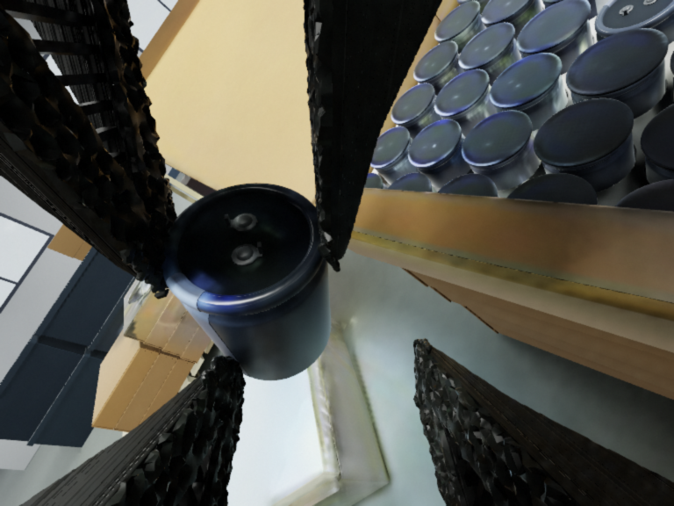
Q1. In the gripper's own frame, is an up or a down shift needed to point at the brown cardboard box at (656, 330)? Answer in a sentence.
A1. It's down.

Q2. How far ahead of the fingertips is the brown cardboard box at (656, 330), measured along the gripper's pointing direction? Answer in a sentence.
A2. It's 2.2 centimetres.

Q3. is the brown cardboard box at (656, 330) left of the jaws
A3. No.

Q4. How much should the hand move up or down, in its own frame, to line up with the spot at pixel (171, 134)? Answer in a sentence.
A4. The TCP, moving up or down in gripper coordinates to center on the spot at pixel (171, 134), needs to go 3.4 centimetres up.

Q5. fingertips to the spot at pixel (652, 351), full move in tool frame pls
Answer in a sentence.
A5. The TCP reaches the spot at pixel (652, 351) after a tool-frame translation of 24.7 centimetres to the right, 9.9 centimetres down and 10.0 centimetres forward.

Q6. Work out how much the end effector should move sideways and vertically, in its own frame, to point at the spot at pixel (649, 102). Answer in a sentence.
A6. It's 17.1 centimetres to the right and 7.1 centimetres up.

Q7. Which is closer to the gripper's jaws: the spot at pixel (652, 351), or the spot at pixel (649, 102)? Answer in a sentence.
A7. Closer one's the spot at pixel (649, 102).

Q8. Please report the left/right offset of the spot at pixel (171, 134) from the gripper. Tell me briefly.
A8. Looks like 18.9 centimetres to the left.

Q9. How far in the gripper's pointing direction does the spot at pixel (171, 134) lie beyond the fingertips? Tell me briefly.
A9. 37.8 centimetres.

